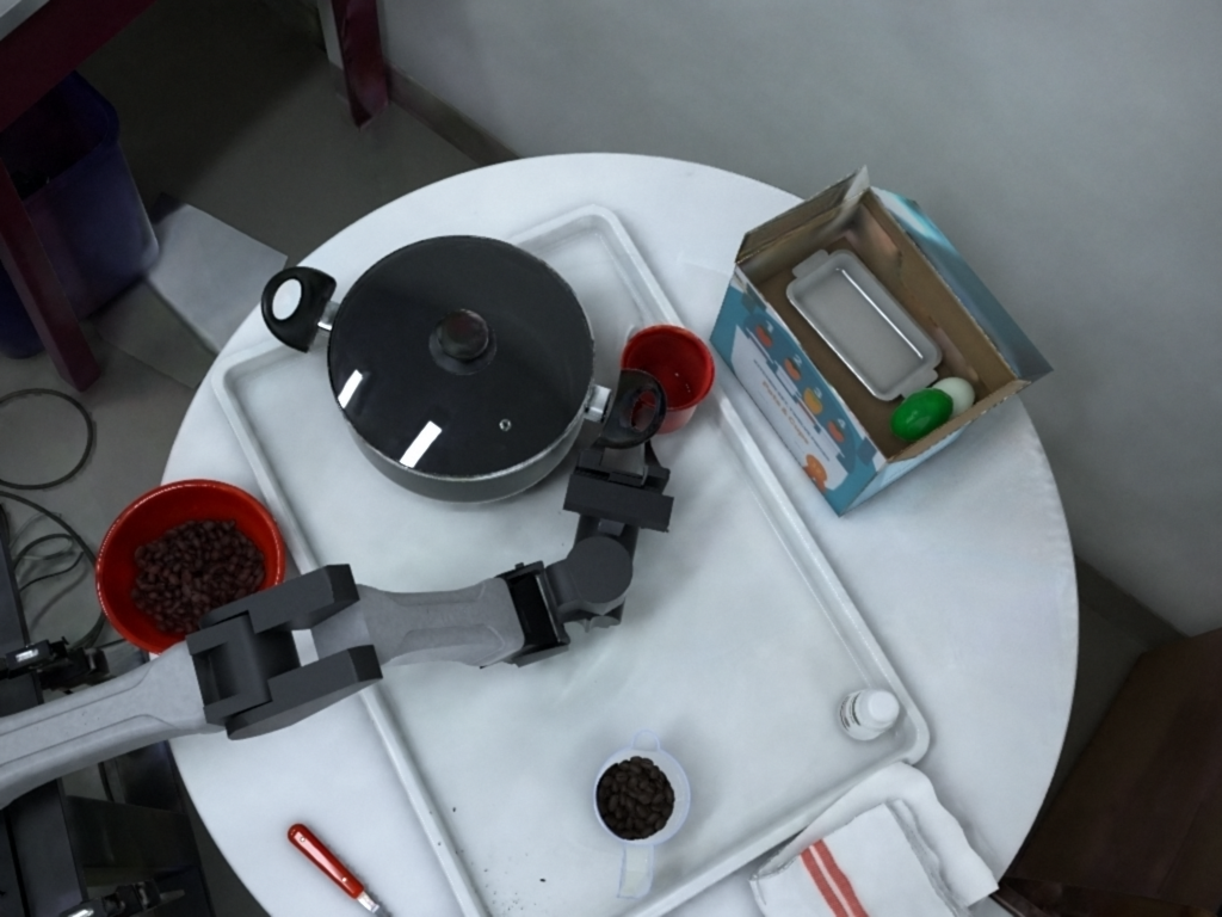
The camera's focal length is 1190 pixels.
Query: How wide is the cookware, so I know how far to open the claw?
Result: about 244 millimetres
Query: How long would a straight line from the small white bottle at (858, 707) to the small tray at (835, 293) be?
Result: about 405 millimetres
Query: How far would I have to move to get from the black pot at (421, 488) to the cookware at (477, 387) in a straight line?
Result: about 112 millimetres
